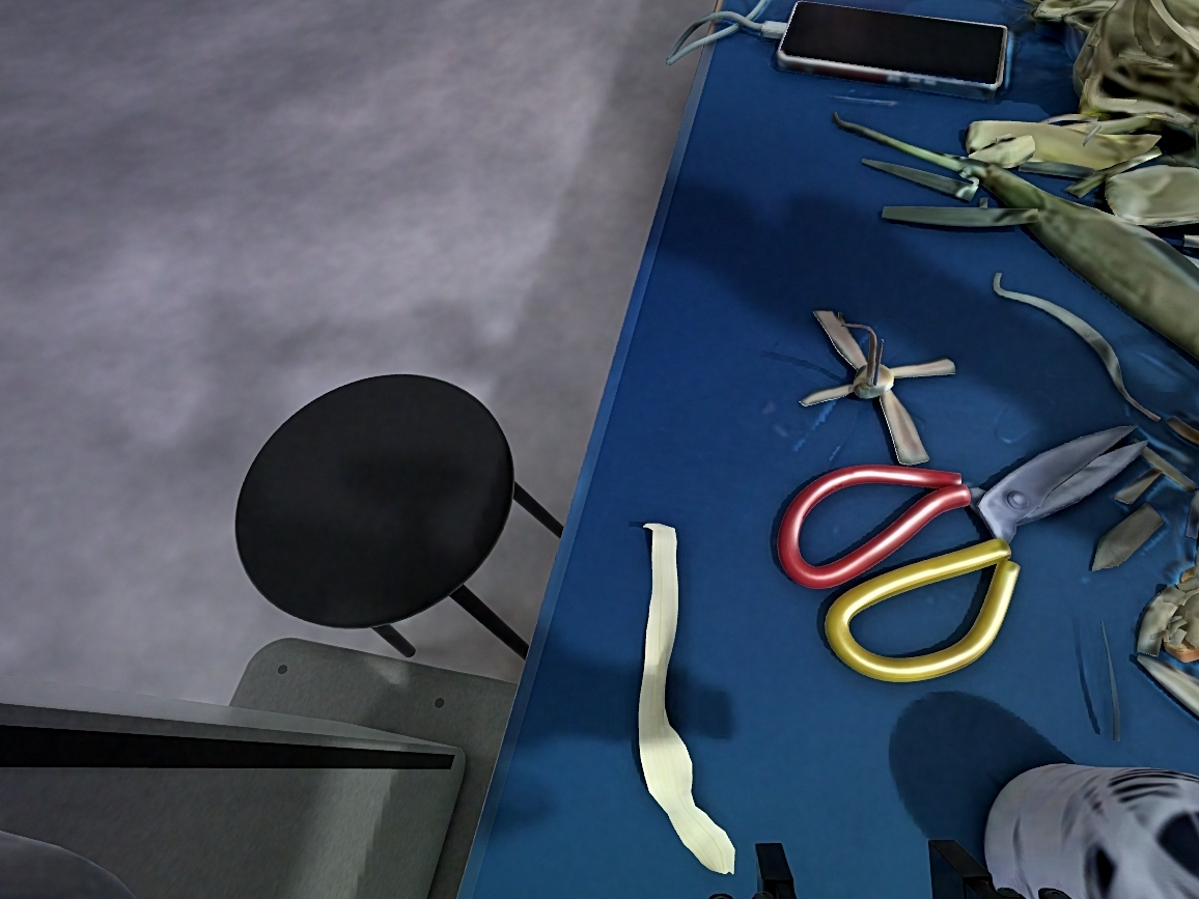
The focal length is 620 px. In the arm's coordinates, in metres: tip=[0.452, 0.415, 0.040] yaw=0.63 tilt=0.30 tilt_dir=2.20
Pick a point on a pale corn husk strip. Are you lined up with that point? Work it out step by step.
Pale corn husk strip: at (690, 824)
Going straight down, the gripper lands at: (794, 838)
Gap right in the image: about -0.047 m
Gap up in the image: about 0.007 m
Image right, in the arm's axes = (cos(yaw), sin(yaw)) = (cos(0.63), sin(0.63)) = (0.808, 0.589)
Image up, in the arm's axes = (-sin(yaw), cos(yaw)) = (-0.589, 0.808)
Move = gap right * image right + gap up * image up = -0.047 * (0.808, 0.589) + 0.007 * (-0.589, 0.808) = (-0.042, -0.022) m
Target = tip + move = (0.452, 0.415) + (-0.042, -0.022) = (0.410, 0.393) m
Distance to move = sqrt((-0.042)^2 + (-0.022)^2) = 0.047 m
Lined up (within 0.02 m)? 0.047 >= 0.02, so no
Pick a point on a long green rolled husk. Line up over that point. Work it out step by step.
Long green rolled husk: at (1177, 288)
Going straight down, the gripper lands at: (794, 838)
Gap right in the image: about 0.250 m
Gap up in the image: about 0.280 m
Image right, in the arm's axes = (cos(yaw), sin(yaw)) = (cos(0.63), sin(0.63)) = (0.808, 0.589)
Image up, in the arm's axes = (-sin(yaw), cos(yaw)) = (-0.589, 0.808)
Move = gap right * image right + gap up * image up = 0.250 * (0.808, 0.589) + 0.280 * (-0.589, 0.808) = (0.037, 0.373) m
Target = tip + move = (0.452, 0.415) + (0.037, 0.373) = (0.489, 0.788) m
Distance to move = sqrt(0.037^2 + 0.373^2) = 0.375 m
Lined up already (within 0.02 m)? 0.375 >= 0.02, so no
